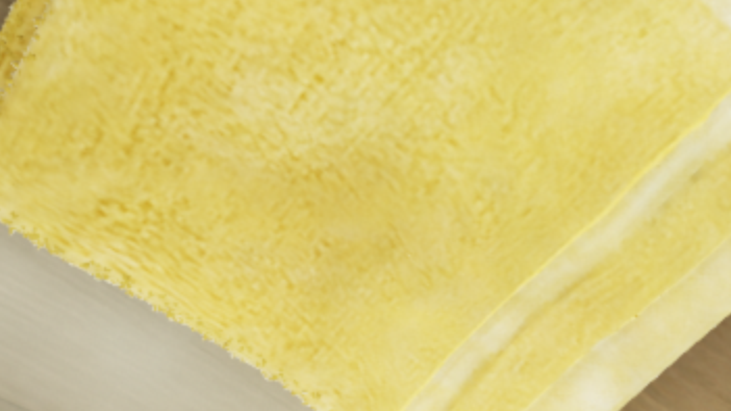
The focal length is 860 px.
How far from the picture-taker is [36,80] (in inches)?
7.62

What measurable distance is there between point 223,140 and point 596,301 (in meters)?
0.100

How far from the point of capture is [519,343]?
0.728 ft

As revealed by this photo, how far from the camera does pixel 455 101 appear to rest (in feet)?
0.619

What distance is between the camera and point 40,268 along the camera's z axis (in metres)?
0.250

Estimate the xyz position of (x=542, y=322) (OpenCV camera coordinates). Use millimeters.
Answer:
(46, 30, 220)

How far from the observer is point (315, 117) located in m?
0.195

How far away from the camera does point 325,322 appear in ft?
0.719

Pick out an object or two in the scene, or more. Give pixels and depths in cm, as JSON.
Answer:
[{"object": "yellow towel", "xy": [532, 230], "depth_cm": 20.4}]

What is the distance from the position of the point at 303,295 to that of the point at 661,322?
3.61 inches

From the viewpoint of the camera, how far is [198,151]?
0.678ft

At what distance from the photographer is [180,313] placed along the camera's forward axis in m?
0.227

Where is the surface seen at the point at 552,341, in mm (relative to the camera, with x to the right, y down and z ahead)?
(49, 35, 220)
